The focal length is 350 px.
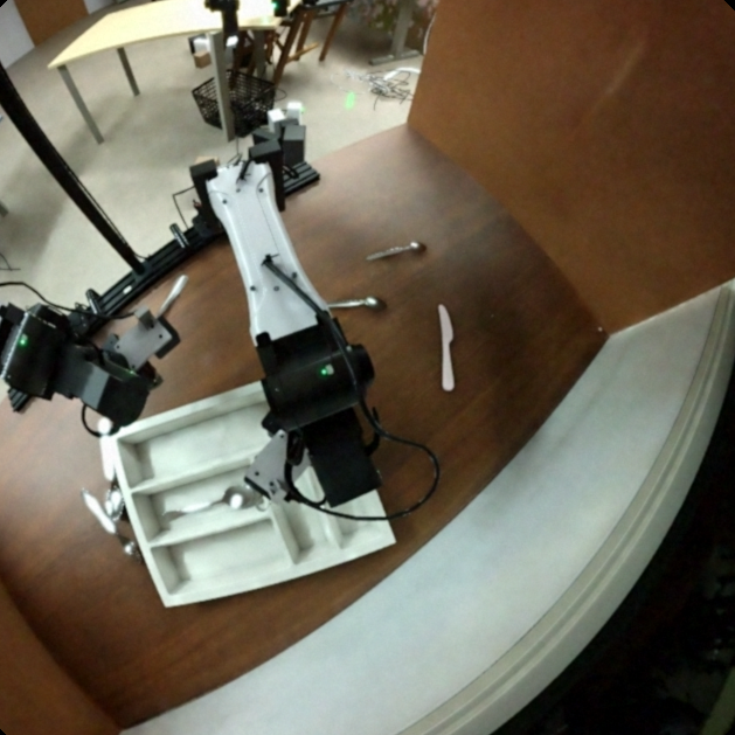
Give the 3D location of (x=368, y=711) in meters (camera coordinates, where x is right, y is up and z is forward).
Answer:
(0.002, -0.376, 0.258)

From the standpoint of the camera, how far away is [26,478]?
1.616 feet

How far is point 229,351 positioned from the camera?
0.626 m

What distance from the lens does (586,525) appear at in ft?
1.055

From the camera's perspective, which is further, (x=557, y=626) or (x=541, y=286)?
(x=541, y=286)

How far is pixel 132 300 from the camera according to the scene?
0.615 metres

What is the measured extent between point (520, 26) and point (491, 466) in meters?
0.866

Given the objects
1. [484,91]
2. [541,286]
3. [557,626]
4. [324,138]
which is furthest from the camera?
[324,138]

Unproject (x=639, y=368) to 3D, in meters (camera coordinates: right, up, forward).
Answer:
(0.488, -0.002, 0.505)

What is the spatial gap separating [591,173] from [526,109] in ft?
0.619

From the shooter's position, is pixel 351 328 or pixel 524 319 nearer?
pixel 351 328

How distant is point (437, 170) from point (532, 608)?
0.915m

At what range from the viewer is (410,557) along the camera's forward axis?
584 millimetres

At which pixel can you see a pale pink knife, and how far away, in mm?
[448,383], 660 mm

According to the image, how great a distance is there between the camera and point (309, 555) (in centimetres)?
53.7

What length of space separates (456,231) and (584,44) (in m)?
0.509

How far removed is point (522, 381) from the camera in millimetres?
693

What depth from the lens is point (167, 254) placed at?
0.636 meters
